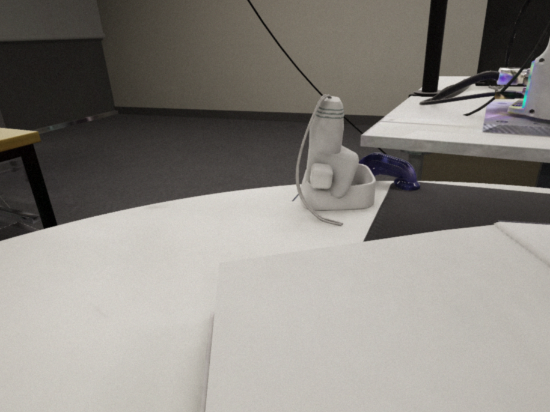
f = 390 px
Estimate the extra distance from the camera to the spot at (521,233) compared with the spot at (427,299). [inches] Approximately 1.9 inches.
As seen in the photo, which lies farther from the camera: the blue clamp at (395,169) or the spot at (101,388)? The blue clamp at (395,169).
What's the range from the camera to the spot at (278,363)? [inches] Approximately 6.9 inches.
